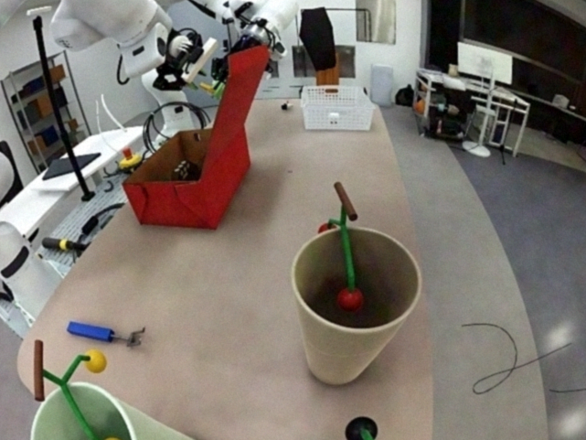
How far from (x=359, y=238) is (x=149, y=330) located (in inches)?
11.35

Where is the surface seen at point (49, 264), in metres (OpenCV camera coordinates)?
(-0.587, 0.107, 0.457)

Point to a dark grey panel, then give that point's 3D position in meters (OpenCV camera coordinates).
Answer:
[59,164], at (-1.213, -0.300, 1.015)

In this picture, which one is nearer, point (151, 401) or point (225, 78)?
point (151, 401)

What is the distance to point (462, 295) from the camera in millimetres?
1304

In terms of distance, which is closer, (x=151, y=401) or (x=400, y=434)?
(x=400, y=434)

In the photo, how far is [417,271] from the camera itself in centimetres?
16.5

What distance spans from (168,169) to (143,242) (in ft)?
0.633

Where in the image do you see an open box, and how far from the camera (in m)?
(195, 209), 0.413 m

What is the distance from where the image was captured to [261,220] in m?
0.458

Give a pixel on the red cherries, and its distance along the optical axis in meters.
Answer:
[352,296], 0.190 meters

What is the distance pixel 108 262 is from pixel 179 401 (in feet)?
0.941

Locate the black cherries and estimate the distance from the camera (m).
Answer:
(364,436), 0.107 m

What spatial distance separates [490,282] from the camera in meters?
1.338

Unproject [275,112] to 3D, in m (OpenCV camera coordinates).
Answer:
(-0.059, -0.380, 0.907)

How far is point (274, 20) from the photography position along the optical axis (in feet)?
1.766

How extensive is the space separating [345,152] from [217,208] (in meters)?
0.353

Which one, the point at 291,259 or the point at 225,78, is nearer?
the point at 291,259

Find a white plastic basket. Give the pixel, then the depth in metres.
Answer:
(346, 116), 0.718 metres

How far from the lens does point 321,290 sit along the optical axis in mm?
235

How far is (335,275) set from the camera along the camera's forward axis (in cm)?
23.0

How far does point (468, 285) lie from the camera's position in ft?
4.411
